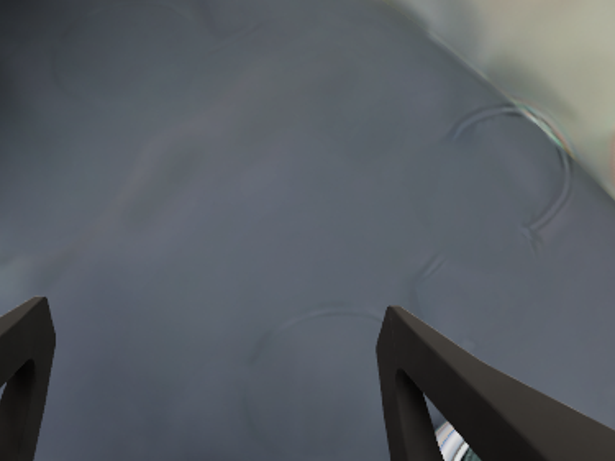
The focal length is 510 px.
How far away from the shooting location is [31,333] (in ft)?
0.306

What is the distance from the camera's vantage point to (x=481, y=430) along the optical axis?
0.238 ft

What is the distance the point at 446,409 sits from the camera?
8.4 cm

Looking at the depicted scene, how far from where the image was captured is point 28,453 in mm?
89

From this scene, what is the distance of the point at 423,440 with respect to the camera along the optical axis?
0.101 metres

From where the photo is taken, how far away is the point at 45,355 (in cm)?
10.1

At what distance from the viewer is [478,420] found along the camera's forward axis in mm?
74

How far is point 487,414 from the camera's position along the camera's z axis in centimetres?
7.1
